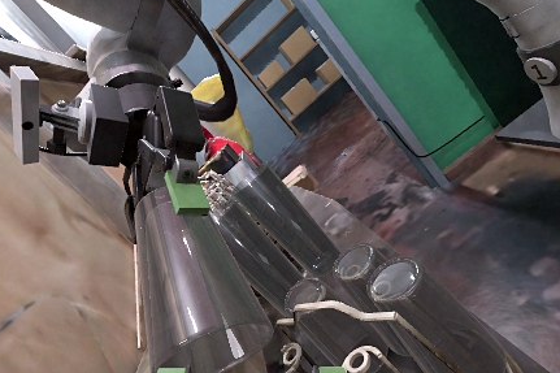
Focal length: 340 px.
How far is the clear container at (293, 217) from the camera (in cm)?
65.6
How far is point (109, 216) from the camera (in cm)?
68.8
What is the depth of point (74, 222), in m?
0.599
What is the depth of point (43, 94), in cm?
84.2
